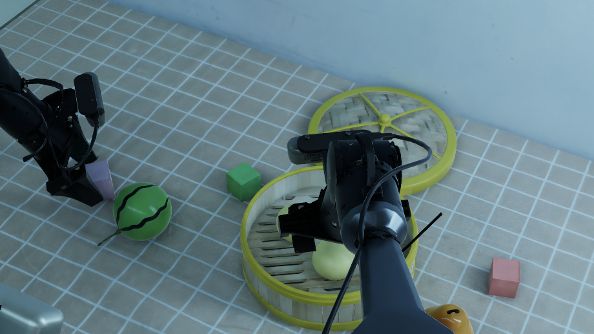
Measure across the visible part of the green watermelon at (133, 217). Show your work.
Physical size ≈ 7.2 cm
Edge pixels: (129, 184), (136, 240)
Apparent size = √((136 - 129)² + (240 - 184)²) = 56 px
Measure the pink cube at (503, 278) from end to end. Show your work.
Physical size ≈ 4.7 cm
Edge pixels: (501, 296), (507, 259)
Apparent size = √((507 - 501)² + (296 - 259)²) = 37 px
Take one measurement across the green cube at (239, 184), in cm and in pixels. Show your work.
Physical size ≈ 4.7 cm
Edge pixels: (231, 193), (254, 169)
Apparent size = √((254 - 231)² + (193 - 169)²) = 33 px
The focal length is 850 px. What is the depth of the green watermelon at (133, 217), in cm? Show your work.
Distance = focal length × physical size / apparent size = 850 × 7.2 / 56 = 109.3 cm
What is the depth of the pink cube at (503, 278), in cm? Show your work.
Distance = focal length × physical size / apparent size = 850 × 4.7 / 37 = 108.0 cm
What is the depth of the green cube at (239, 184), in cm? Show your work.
Distance = focal length × physical size / apparent size = 850 × 4.7 / 33 = 121.1 cm
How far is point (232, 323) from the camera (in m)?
1.03
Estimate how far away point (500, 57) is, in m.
1.21
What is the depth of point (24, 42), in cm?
141.1
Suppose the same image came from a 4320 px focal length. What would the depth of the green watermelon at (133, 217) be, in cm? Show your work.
Distance = focal length × physical size / apparent size = 4320 × 7.2 / 56 = 555.4 cm
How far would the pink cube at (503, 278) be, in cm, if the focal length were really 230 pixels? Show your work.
Distance = focal length × physical size / apparent size = 230 × 4.7 / 37 = 29.2 cm
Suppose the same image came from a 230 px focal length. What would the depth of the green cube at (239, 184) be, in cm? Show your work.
Distance = focal length × physical size / apparent size = 230 × 4.7 / 33 = 32.8 cm
